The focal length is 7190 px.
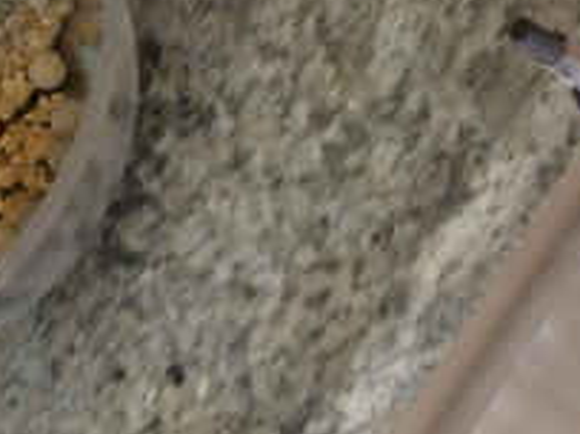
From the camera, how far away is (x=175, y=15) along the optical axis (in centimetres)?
283.0

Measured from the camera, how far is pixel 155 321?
9.106 feet

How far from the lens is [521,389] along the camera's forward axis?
278.9 centimetres

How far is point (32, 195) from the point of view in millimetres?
2842

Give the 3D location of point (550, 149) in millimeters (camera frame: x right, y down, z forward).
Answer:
(97, -25, 2694)

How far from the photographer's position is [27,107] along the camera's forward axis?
9.392ft

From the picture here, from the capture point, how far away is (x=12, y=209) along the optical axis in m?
2.83

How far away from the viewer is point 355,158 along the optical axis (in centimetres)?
273.9

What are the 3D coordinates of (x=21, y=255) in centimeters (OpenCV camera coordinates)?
(-10.2, 1.5, 272.2)

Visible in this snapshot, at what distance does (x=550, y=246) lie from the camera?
9.157 ft

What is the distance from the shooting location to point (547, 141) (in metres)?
2.69

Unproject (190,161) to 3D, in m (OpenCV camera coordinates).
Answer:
(-0.039, -0.022, 2.795)
